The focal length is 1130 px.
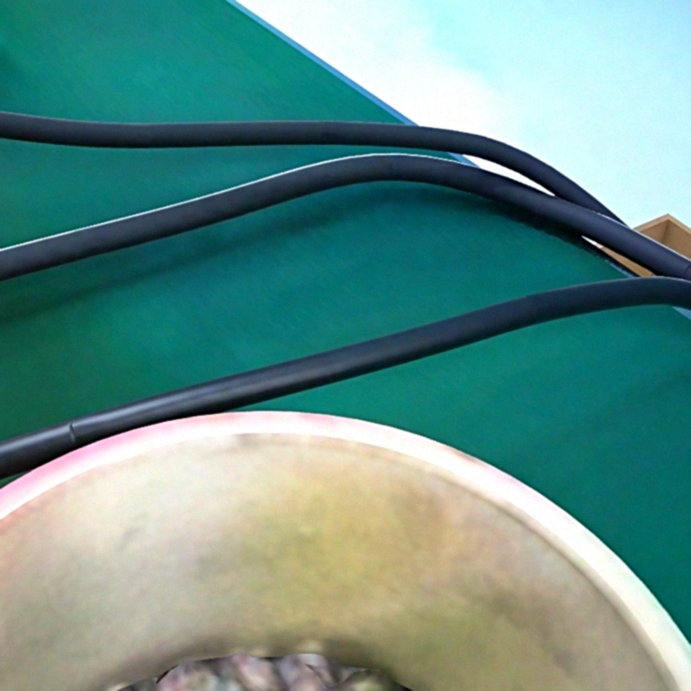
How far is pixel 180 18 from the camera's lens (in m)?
0.309

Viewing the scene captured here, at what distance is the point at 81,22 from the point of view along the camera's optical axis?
0.303m

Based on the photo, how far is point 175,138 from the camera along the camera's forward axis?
21.5 centimetres

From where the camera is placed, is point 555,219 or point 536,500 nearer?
point 536,500

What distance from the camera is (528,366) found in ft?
0.705

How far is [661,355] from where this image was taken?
0.722 ft

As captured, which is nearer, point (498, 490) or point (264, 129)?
point (498, 490)

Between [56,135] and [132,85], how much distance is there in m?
0.082

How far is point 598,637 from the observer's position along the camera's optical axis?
0.392 ft

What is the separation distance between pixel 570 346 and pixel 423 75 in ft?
5.380

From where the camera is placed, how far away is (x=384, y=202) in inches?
9.90

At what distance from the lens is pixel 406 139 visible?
0.774 ft

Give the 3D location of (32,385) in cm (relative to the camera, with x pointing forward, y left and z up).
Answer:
(20.2, 5.6, -0.7)

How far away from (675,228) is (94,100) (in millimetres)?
563

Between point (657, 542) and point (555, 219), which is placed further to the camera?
point (555, 219)

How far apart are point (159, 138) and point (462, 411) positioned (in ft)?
0.251

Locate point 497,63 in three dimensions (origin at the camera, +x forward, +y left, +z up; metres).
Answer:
(1.846, -0.248, 0.461)
